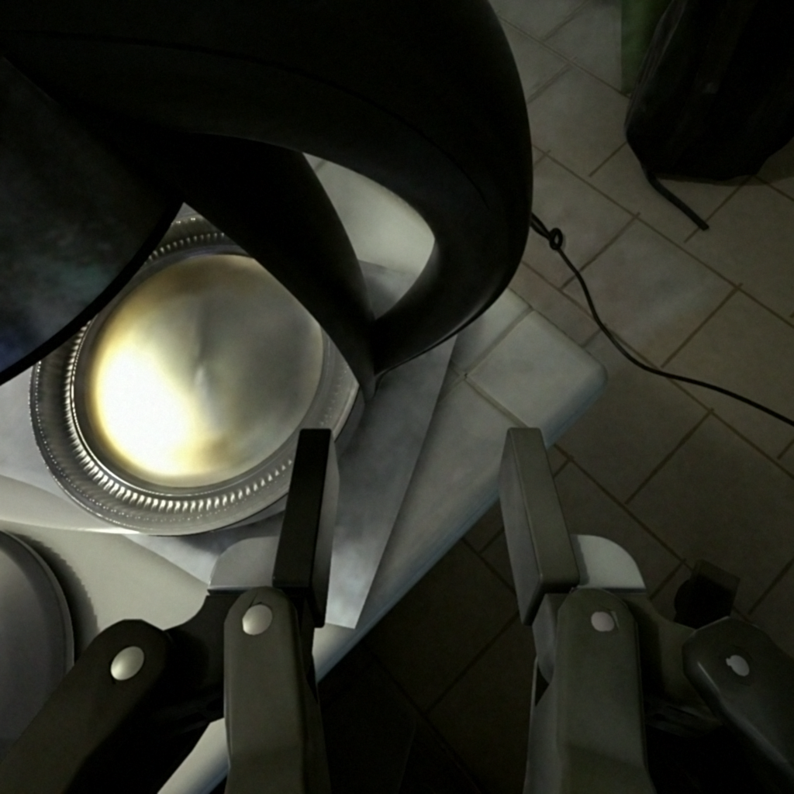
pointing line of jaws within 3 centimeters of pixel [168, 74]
nope
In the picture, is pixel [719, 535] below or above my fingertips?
below
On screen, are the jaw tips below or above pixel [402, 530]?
above
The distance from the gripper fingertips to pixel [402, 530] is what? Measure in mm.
124 millimeters
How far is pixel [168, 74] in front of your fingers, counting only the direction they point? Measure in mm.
8 millimeters
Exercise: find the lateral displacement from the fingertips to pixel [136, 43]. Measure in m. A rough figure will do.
0.04 meters left
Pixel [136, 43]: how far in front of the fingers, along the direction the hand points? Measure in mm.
7 millimeters
